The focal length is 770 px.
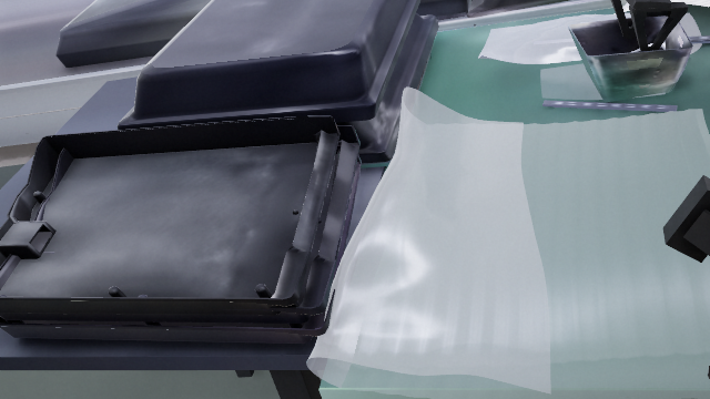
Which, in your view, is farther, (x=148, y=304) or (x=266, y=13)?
(x=266, y=13)

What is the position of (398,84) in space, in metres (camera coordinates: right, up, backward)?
(0.063, 0.166, -1.113)

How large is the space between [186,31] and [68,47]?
0.578 meters

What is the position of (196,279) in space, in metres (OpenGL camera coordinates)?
(-0.161, -0.082, -0.782)

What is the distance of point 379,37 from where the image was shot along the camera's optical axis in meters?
1.012

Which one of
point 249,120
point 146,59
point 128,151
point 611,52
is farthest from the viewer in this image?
point 146,59

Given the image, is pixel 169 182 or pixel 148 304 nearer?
pixel 148 304

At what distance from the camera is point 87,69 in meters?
1.576

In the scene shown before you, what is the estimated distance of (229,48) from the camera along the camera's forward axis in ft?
3.285

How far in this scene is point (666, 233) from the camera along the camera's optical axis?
472 millimetres

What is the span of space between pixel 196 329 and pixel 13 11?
1685mm

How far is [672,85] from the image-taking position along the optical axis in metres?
0.990

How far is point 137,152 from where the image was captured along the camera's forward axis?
1.011m

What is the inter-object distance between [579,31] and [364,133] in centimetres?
35.3

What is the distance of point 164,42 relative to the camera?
1511 millimetres

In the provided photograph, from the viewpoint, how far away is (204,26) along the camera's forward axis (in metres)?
1.101

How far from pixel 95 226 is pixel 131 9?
748 mm
